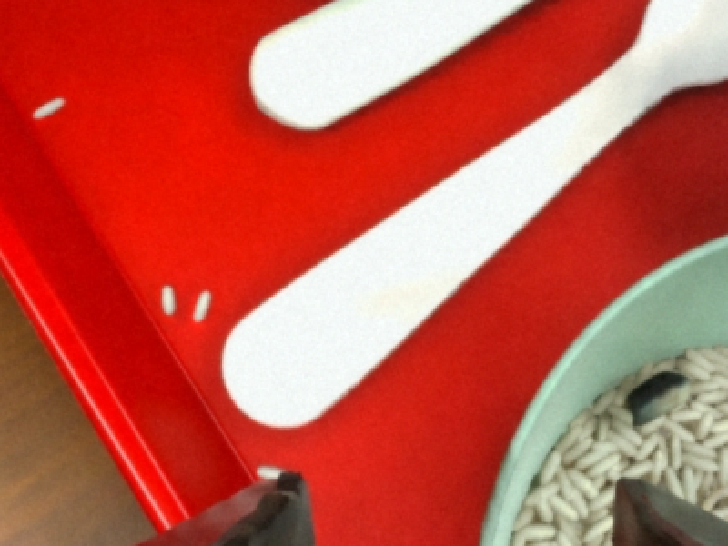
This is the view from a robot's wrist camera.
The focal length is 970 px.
How much more distant than pixel (x=614, y=315) is pixel (x=308, y=51), in cm?
about 5.3 centimetres

Now find how far the white spoon @ (x=424, y=26) is from pixel (x=308, y=51). Use cm.
about 2.3 centimetres

What depth would a depth sensor at the camera report for pixel (x=66, y=494), in cm?
about 17.4 centimetres

